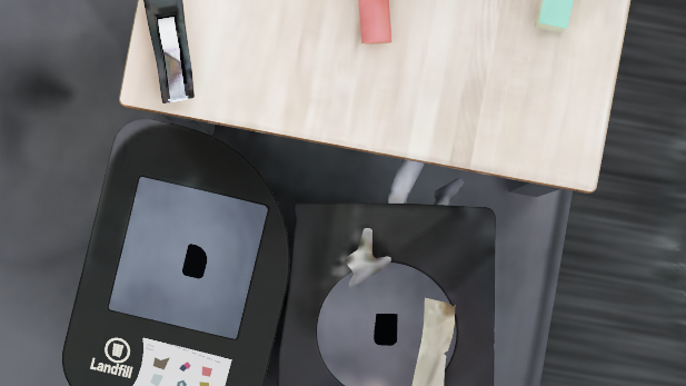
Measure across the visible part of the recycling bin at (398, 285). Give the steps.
Real size ≈ 29.8 cm
Edge pixels: (281, 338), (494, 341)
Apparent size = √((494 - 281)² + (341 - 338)²) = 213 px
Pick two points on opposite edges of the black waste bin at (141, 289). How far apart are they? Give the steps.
Real size ≈ 28.1 cm
Edge pixels: (85, 256), (283, 303)
Apparent size = √((283 - 85)² + (303 - 256)²) = 204 px
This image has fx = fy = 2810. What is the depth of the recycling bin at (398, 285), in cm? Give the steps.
Distance from the camera = focal length × real size / apparent size = 2810 × 29.8 / 213 = 393.1 cm
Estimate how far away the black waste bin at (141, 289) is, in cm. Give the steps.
Distance from the camera = focal length × real size / apparent size = 2810 × 28.1 / 204 = 387.1 cm
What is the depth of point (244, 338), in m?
3.91
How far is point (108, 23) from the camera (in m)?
4.44
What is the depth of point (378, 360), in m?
4.13
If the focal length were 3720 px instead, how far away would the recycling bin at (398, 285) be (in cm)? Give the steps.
Distance from the camera = focal length × real size / apparent size = 3720 × 29.8 / 213 = 520.5 cm
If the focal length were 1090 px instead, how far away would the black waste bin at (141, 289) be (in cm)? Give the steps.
Distance from the camera = focal length × real size / apparent size = 1090 × 28.1 / 204 = 150.1 cm
